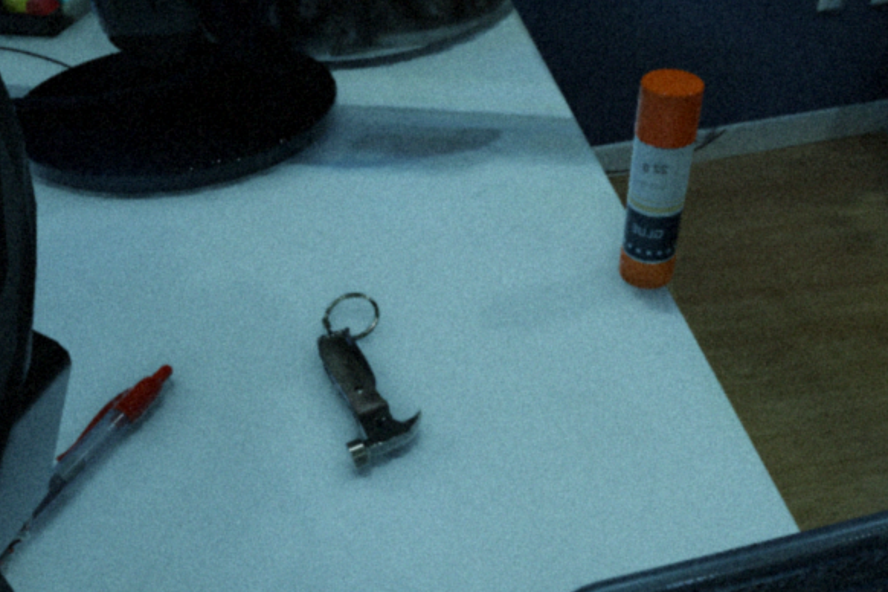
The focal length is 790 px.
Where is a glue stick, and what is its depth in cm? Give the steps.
Pixel: (669, 173)
Edge pixels: (625, 210), (681, 217)
Size in the image = sqrt((681 - 625)^2 + (217 - 210)^2) = 56 px
Actual size: about 2.6 cm
Distance from the camera = focal length * actual size / size in the image = 790 * 2.6 / 56 = 36.7 cm
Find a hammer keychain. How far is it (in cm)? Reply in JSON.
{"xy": [341, 344], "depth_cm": 33.9}
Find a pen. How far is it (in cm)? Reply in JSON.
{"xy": [119, 406], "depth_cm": 31.4}
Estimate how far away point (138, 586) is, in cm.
26.6
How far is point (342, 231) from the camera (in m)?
0.428
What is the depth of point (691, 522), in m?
0.286
